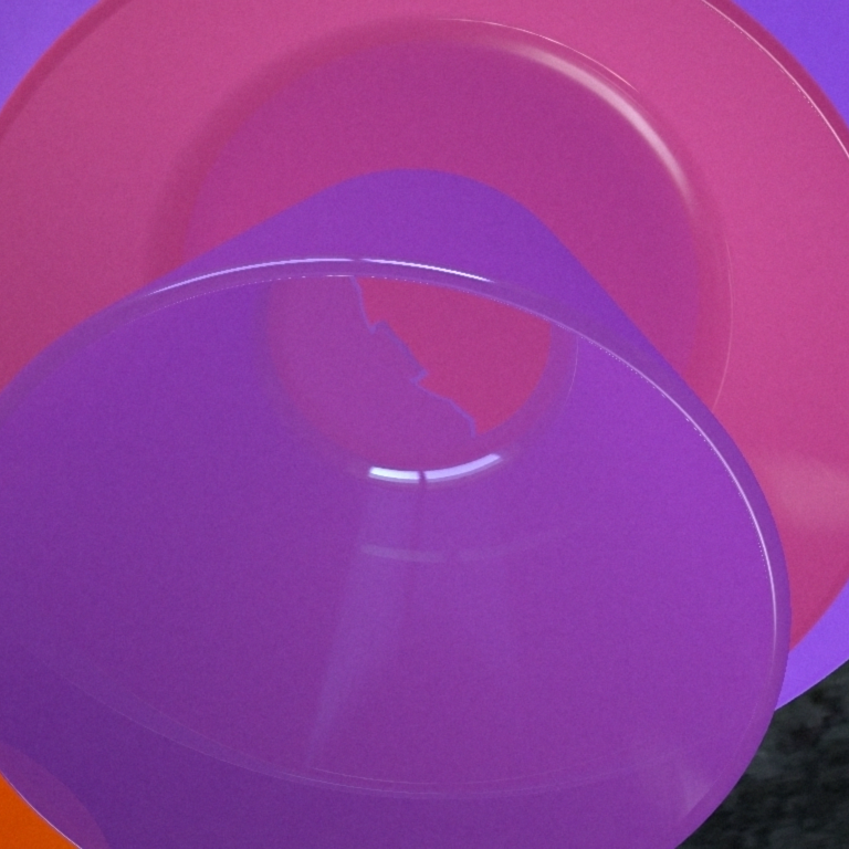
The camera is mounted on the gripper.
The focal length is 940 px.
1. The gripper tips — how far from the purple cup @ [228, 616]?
4.6 centimeters.
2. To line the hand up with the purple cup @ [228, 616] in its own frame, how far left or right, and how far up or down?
Left 2.6 centimeters, then down 2.4 centimeters.
